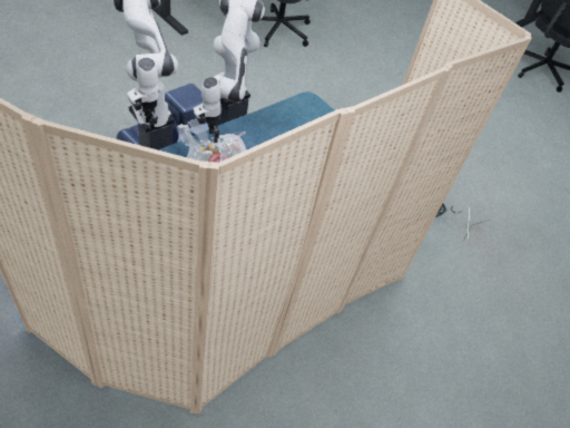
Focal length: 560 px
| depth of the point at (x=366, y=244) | 2.76 metres. |
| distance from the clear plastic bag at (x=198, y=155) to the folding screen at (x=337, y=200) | 0.89 metres. |
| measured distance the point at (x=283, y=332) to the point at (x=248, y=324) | 0.44 metres. |
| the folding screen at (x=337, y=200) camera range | 2.15 metres. |
